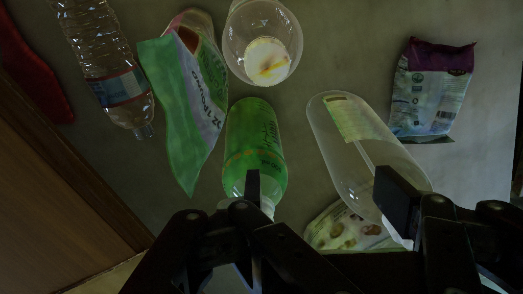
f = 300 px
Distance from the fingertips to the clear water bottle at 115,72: 26.8 cm.
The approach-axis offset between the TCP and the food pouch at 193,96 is 7.2 cm.
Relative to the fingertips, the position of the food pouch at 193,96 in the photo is higher.
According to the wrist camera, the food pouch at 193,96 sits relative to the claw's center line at 3.6 cm up.
